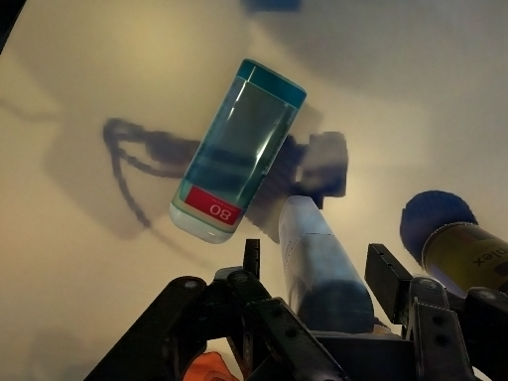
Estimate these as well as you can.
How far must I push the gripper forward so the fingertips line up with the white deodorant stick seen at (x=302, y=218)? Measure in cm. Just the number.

1.2

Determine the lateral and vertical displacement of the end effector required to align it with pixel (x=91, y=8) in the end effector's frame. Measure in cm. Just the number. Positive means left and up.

(13.5, 13.8)

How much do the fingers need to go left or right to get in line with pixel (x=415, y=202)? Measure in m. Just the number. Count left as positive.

-0.084

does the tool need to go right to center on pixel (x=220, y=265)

nope

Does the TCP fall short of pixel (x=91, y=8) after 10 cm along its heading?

nope

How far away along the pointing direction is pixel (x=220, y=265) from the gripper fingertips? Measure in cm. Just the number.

6.3

